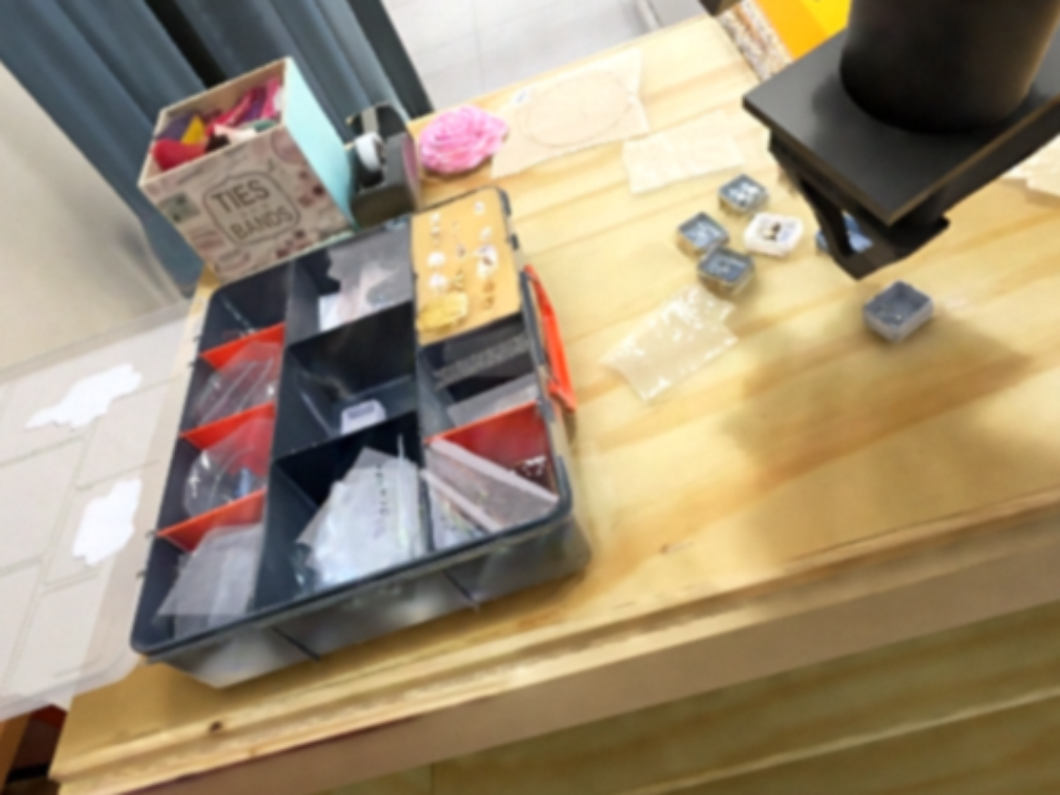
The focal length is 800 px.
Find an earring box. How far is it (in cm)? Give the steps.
Position in the image: (903, 320)
Endpoints: (873, 329), (920, 292)
Size in the image = sqrt((920 - 873)^2 + (329 - 292)^2) = 60 px
Real size: about 2.7 cm
Depth = focal length * real size / size in the image = 800 * 2.7 / 60 = 36.0 cm
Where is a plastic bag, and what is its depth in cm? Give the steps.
Position in the image: (690, 331)
Endpoints: (624, 378), (725, 302)
Size in the image = sqrt((725 - 624)^2 + (378 - 302)^2) = 126 px
Real size: about 6.3 cm
Depth = focal length * real size / size in the image = 800 * 6.3 / 126 = 40.0 cm
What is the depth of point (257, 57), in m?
1.394
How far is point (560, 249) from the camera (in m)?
0.470
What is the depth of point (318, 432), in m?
0.407
